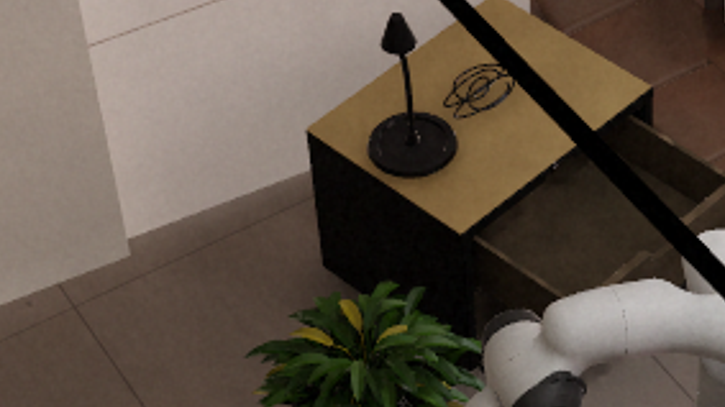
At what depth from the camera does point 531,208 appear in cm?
464.1

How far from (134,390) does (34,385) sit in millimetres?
192

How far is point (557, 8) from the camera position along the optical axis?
16.359 ft

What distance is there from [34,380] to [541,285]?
1015mm

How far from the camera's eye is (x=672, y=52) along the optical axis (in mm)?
4888

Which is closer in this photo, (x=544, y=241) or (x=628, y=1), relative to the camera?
(x=544, y=241)

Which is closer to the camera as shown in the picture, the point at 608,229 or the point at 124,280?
the point at 608,229

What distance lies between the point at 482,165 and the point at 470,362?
382 mm

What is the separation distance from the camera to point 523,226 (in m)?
4.611

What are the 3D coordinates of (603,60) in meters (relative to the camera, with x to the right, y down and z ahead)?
(0.445, -0.265, 4.669)

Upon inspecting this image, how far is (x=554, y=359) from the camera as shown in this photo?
11.979 ft

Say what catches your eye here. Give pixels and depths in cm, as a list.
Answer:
- lamp (403, 147): 452.3 cm

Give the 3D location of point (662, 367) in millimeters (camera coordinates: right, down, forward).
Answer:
(551, 302, 4638)

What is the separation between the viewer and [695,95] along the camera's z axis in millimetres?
4796

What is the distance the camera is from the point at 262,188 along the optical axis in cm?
503.9

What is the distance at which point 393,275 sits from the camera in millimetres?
4660

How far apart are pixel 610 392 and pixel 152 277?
3.051 ft
